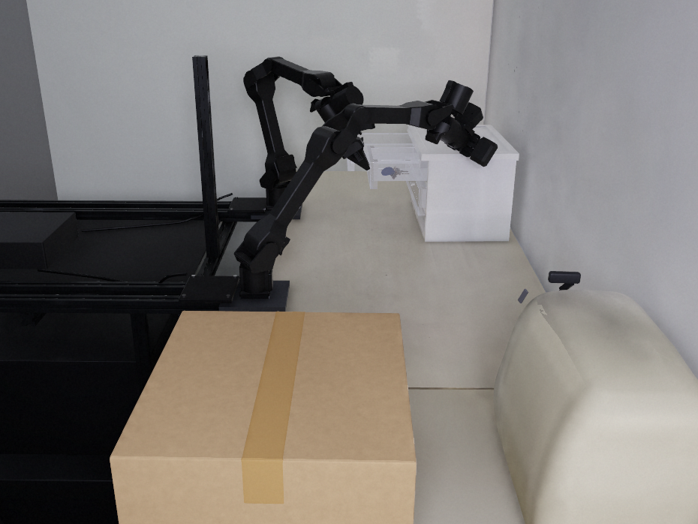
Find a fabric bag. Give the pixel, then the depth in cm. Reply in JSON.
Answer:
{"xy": [613, 423], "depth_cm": 81.3}

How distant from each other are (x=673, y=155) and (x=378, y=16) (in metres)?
1.56

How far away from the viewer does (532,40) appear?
1.84 meters

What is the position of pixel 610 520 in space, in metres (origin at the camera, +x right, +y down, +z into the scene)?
(0.301, 0.298, 0.859)

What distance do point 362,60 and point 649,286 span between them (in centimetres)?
158.1

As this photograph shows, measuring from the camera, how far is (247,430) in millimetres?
839

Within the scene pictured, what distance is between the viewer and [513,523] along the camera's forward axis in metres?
0.99

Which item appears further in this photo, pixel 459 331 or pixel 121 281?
pixel 121 281

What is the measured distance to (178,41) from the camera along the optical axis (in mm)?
2439

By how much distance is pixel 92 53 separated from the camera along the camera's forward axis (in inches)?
96.74

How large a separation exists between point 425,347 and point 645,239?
47.7 cm

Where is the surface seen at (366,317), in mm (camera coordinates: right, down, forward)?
(26, 82, 1106)

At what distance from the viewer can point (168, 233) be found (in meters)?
2.03

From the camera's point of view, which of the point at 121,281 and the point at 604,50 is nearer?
the point at 604,50

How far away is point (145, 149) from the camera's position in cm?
258.3

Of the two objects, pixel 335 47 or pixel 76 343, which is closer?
pixel 76 343

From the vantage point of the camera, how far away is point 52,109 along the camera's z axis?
253.3 centimetres

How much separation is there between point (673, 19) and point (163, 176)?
1939mm
